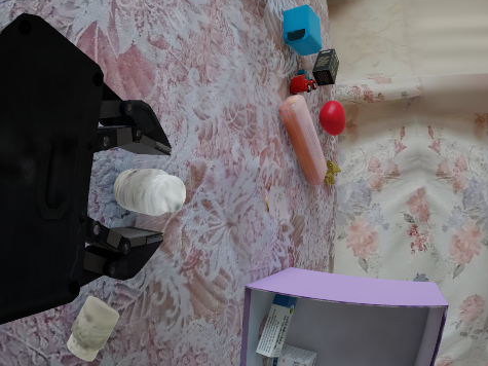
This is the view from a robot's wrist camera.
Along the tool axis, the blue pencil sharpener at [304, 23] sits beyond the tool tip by 181mm.
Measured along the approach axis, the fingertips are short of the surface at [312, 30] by 191mm.
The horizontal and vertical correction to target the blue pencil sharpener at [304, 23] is 126mm right and 278mm up.
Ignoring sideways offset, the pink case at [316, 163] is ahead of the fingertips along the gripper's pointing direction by 255mm.
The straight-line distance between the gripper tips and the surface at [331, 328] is 354mm.
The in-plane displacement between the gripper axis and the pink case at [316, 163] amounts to 137mm right and 59mm up.
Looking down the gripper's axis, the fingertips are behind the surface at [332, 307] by 237mm.
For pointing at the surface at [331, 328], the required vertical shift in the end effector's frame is down.
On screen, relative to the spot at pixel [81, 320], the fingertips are higher.
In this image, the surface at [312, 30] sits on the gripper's right.
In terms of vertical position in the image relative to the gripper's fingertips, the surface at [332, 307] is further down.
